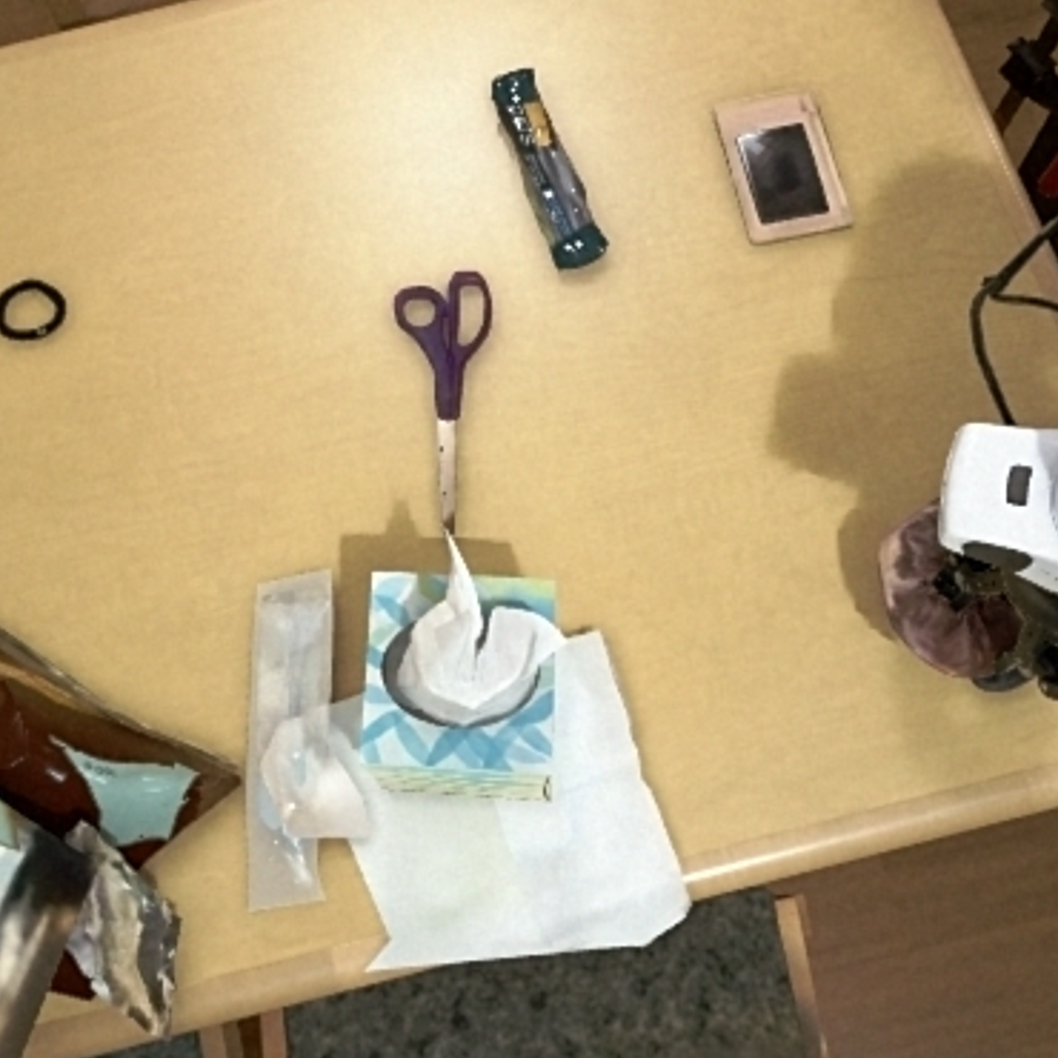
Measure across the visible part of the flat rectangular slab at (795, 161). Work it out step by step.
Physical span ≈ 7.7 cm
Opposite edges: (732, 181), (831, 151)
Apparent span = √((831 - 732)² + (181 - 151)²) = 103 px
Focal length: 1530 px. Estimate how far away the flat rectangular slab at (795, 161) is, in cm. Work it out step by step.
Depth = focal length × physical span / apparent span = 1530 × 7.7 / 103 = 114.4 cm
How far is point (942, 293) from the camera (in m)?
1.10
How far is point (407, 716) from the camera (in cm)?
88.0
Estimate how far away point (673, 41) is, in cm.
119.8
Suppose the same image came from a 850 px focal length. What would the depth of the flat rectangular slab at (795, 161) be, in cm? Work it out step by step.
Depth = focal length × physical span / apparent span = 850 × 7.7 / 103 = 63.5 cm
